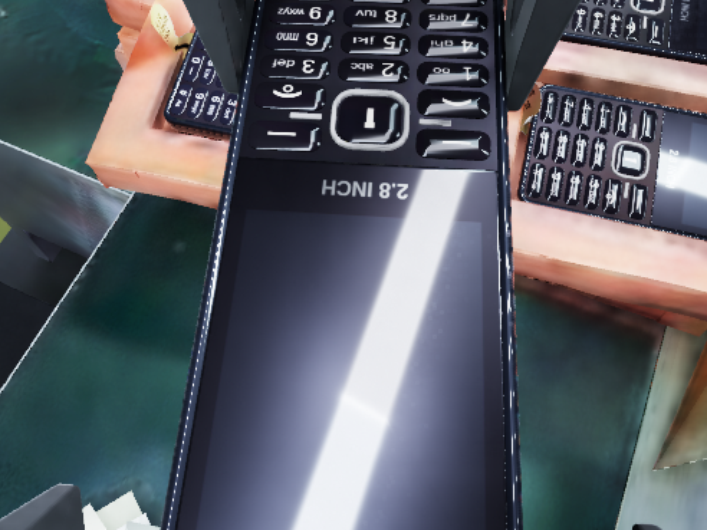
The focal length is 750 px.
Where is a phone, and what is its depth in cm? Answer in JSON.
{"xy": [321, 315], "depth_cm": 12.9}
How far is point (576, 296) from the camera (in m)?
0.396
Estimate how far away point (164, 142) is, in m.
0.308
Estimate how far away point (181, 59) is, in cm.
32.8
